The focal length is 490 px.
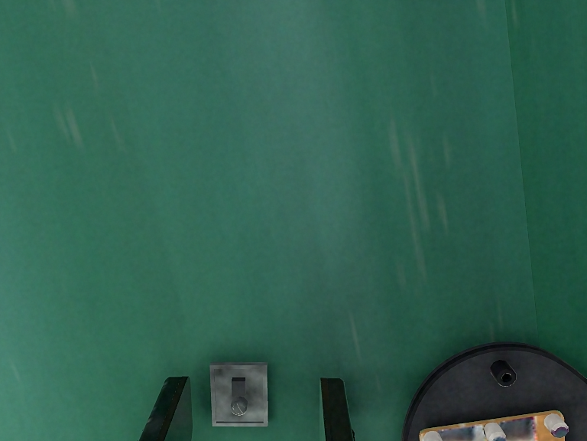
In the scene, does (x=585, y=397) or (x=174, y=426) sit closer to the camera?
(x=174, y=426)

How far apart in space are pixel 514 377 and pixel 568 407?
0.083 feet

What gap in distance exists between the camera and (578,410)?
151 mm

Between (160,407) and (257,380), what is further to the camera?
(257,380)

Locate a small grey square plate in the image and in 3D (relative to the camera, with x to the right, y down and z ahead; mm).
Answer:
(240, 387), at (-16, 50, 147)

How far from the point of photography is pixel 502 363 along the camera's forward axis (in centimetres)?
14.4

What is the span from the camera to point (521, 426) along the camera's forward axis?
0.147 meters

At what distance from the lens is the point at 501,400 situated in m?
0.150

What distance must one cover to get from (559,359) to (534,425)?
0.021m

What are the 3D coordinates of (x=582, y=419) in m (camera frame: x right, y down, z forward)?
(0.089, 0.061, 0.151)

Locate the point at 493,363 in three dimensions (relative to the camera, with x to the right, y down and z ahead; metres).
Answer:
(0.059, 0.042, 0.146)

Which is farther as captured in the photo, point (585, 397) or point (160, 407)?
point (585, 397)

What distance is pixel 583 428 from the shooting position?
0.152 meters

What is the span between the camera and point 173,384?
0.447 feet

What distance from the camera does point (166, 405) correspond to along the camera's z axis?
0.418ft

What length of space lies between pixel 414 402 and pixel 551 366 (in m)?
0.042

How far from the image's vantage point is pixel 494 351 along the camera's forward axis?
146 millimetres
